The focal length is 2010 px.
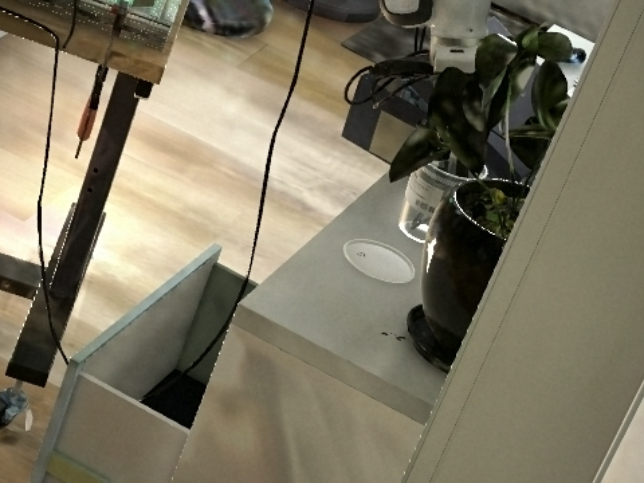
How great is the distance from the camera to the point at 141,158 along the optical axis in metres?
4.436

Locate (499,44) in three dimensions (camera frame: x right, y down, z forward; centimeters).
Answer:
(23.3, -25.7, 263.5)

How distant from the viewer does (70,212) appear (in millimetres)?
3853

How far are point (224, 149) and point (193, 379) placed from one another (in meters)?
1.223

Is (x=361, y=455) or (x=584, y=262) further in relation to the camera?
(x=361, y=455)

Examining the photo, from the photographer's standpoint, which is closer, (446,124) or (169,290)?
(446,124)

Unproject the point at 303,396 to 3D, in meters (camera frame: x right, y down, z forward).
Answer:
(-0.025, 0.216, 2.801)

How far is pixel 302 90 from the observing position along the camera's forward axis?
5.053 metres

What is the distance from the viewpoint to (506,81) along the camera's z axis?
2.688 metres

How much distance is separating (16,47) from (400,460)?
2232 millimetres

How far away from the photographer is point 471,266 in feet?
8.895

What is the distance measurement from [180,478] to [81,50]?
2.227 ft

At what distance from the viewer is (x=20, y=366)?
10.984 ft

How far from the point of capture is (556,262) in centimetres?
175.5

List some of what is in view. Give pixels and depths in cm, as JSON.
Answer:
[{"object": "potted plant", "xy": [474, 215], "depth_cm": 279.9}, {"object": "round disc", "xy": [368, 258], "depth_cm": 303.3}]

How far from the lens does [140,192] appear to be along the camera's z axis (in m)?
4.300

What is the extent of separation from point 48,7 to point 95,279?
0.926 metres

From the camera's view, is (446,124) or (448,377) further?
(446,124)
